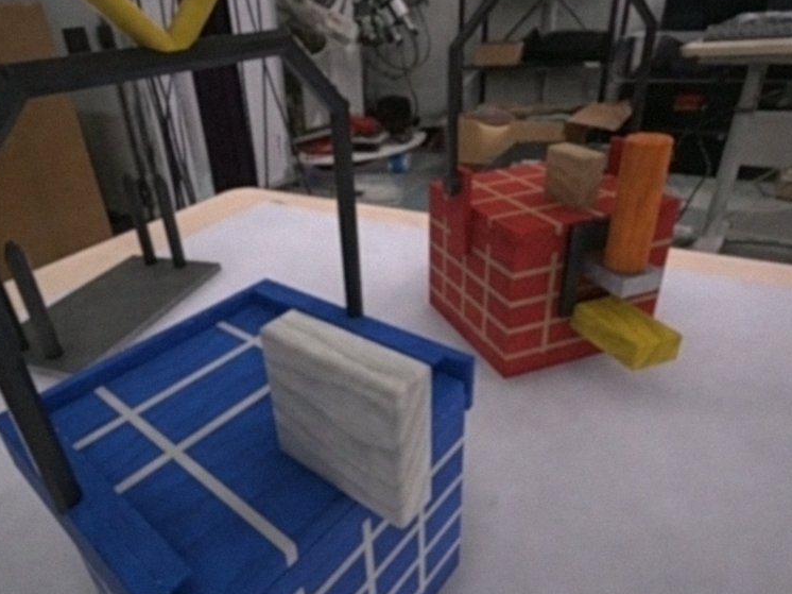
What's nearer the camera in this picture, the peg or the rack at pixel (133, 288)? peg
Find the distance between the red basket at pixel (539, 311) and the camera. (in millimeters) 205
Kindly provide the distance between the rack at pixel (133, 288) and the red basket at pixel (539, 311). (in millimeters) 224
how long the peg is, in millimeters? 45
